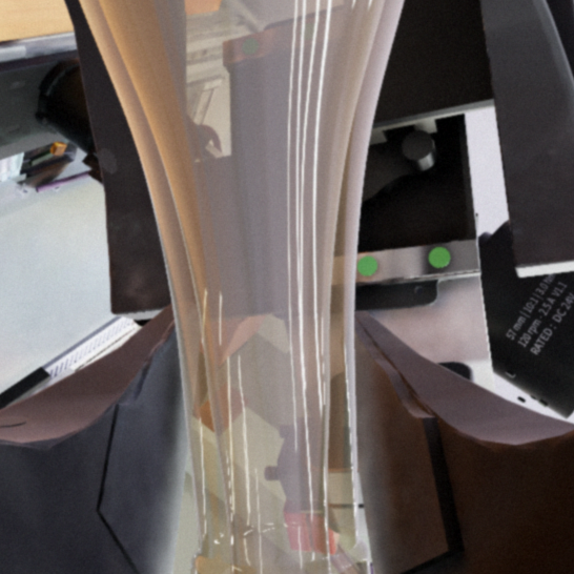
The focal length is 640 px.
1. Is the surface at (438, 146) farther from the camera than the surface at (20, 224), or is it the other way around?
the surface at (20, 224)
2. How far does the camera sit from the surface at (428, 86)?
0.179 m
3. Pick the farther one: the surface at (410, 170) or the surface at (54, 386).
the surface at (410, 170)
